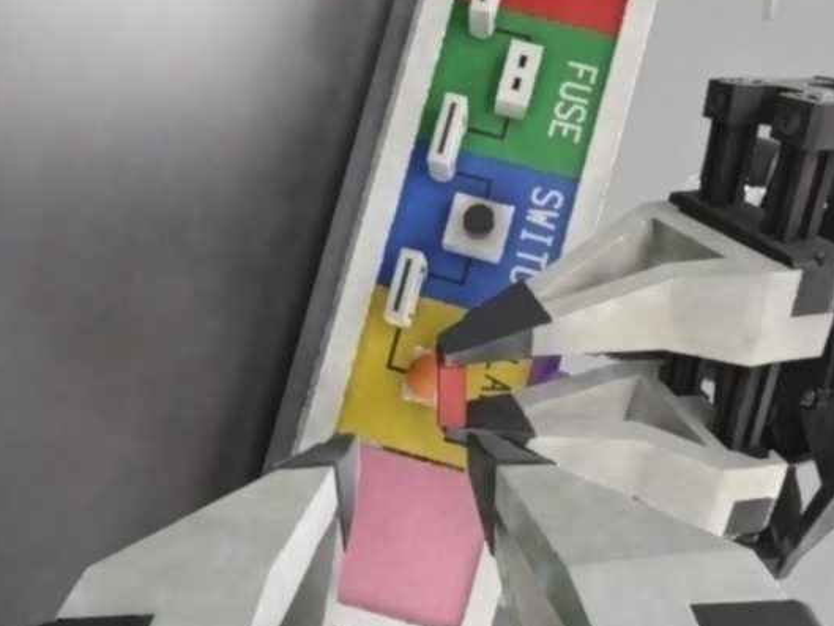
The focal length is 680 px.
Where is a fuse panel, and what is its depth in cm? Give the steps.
Location: (558, 65)
Endpoints: (435, 67), (598, 109)
Span in pixels = sqrt((598 - 435)^2 + (109 - 67)^2) = 168 px
True span ≈ 8.9 cm
Depth = focal length * true span / span in pixels = 680 * 8.9 / 168 = 36.0 cm
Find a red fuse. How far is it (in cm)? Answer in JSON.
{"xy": [453, 382], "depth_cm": 17.8}
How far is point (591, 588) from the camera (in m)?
0.08
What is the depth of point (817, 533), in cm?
20.3
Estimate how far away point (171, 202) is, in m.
0.29
